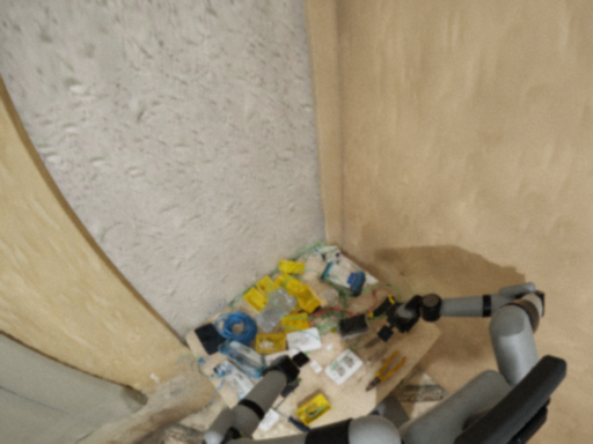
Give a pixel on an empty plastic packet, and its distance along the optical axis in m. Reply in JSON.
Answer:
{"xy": [282, 301], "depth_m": 1.099}

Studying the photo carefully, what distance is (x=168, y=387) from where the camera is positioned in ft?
3.724

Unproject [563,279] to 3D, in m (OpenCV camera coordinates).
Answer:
(0.764, 0.164, 0.552)

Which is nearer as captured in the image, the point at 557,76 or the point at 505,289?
the point at 557,76

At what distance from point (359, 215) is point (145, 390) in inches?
50.58

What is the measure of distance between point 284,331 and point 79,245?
2.502ft

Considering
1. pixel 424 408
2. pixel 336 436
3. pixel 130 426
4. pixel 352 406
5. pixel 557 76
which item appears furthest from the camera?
pixel 424 408

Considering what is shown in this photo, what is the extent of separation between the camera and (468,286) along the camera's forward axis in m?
0.902

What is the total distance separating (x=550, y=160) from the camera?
1.557ft

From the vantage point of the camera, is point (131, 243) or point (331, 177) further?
point (331, 177)

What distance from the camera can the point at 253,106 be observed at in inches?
30.50

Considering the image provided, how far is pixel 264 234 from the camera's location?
1097 mm

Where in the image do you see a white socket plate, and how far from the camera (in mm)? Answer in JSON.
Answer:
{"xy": [305, 343], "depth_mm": 996}

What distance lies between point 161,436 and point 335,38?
7.366 ft

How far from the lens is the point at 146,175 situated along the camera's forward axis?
2.194 ft

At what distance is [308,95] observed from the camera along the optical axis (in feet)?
2.886

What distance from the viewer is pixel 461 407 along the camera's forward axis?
313mm

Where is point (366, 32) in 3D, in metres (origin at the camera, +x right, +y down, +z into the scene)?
(0.208, -0.563, 0.704)

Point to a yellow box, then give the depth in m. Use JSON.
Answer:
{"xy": [287, 267], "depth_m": 1.215}

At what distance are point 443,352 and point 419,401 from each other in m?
0.428
